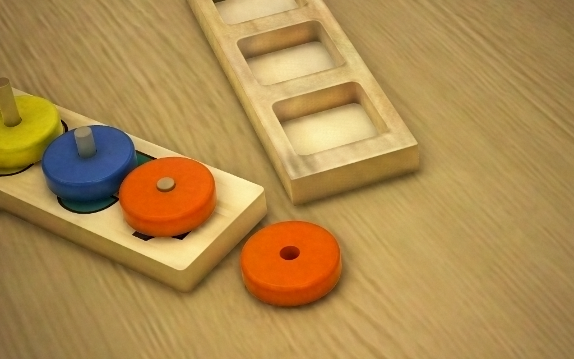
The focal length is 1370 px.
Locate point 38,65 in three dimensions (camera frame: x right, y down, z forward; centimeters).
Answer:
(-11.5, -5.3, 63.4)

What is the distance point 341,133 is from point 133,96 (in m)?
0.10

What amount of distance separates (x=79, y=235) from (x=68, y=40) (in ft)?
0.48

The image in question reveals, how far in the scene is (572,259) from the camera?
0.51 m

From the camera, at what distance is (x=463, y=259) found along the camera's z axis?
1.683 ft

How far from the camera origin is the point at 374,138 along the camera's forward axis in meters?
0.55

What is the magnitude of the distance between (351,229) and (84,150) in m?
0.11

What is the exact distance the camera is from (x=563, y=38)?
613 millimetres

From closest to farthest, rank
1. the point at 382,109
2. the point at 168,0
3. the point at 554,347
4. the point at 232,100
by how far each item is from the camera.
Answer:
1. the point at 554,347
2. the point at 382,109
3. the point at 232,100
4. the point at 168,0

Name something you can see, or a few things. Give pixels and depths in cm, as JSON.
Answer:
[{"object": "orange disc", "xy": [191, 205], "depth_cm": 51.5}, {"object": "slotted wooden tray", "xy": [351, 137], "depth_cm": 57.0}]

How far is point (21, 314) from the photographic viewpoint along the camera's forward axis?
512 millimetres

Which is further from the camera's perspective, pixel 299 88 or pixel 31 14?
pixel 31 14

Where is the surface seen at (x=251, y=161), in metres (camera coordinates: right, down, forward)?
(-0.014, -0.008, 0.568)

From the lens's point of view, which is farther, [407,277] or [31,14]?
[31,14]

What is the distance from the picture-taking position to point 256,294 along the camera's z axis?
1.655ft

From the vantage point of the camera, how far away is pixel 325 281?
500 mm

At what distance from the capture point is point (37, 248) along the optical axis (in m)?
0.54

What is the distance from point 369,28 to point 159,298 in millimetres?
186
